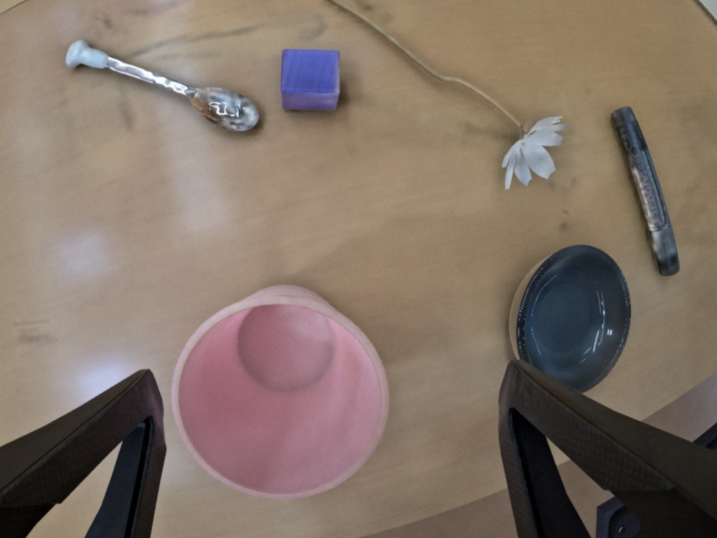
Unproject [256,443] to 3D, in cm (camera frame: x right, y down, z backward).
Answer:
(-4.4, 7.6, -16.8)

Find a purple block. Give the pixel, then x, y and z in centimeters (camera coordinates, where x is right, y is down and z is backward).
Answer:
[317,78], at (-2.1, -10.2, -20.8)

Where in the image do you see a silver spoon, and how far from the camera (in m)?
(219,104), 0.227 m

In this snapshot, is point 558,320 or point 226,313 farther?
point 558,320

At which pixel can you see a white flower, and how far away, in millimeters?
(528, 149), 235 millimeters

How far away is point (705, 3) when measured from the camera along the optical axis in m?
0.290

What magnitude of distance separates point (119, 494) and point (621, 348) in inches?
10.90

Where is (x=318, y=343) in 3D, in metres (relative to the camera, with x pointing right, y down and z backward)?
(-0.022, 0.042, -0.236)

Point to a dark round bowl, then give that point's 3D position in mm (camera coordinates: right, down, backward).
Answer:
(585,287), at (148, 11, -248)

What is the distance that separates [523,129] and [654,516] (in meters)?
0.231

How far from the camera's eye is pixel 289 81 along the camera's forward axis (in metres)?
0.206

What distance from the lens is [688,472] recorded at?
44 millimetres

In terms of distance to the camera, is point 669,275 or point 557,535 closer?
point 557,535

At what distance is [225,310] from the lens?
0.134 meters

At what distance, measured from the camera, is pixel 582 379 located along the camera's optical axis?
0.237 meters

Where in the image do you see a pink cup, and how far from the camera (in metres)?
[286, 390], 0.233 metres

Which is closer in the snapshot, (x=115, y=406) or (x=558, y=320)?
(x=115, y=406)

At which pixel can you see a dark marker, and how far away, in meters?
(649, 189), 0.256 meters

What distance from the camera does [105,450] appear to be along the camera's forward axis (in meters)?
0.066

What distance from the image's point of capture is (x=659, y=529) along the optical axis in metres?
0.043

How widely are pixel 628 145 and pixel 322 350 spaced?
0.260 m

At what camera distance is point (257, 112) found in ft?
0.740

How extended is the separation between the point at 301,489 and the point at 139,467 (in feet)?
0.247
